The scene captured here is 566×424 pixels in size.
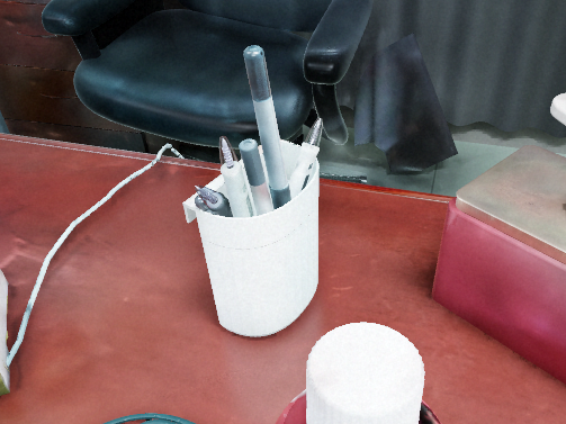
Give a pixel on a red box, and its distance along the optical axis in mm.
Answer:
(483,268), 319 mm

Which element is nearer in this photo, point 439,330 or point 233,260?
point 233,260

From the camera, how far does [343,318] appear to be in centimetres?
36.1

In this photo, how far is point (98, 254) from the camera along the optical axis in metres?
0.428

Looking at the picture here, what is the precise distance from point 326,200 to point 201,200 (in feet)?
0.639

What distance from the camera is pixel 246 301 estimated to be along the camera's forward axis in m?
0.329

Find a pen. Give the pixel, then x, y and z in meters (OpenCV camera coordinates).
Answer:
(258,173), at (-0.012, -0.019, 0.278)

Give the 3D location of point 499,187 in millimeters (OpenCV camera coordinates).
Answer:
(131, -15, 324)

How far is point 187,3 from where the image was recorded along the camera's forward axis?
1.541 metres

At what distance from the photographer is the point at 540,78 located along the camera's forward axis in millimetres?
1762

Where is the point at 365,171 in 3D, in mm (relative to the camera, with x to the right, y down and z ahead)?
(271, -132, 1793)

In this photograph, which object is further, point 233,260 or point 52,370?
point 52,370

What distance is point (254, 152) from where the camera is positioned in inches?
10.62

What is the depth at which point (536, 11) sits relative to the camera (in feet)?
5.296

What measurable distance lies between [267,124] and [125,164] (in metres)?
0.299

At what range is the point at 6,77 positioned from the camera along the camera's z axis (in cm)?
158.0

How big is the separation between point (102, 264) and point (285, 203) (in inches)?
7.22

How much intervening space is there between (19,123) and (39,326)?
145.4cm

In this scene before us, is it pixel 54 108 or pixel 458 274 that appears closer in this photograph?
pixel 458 274
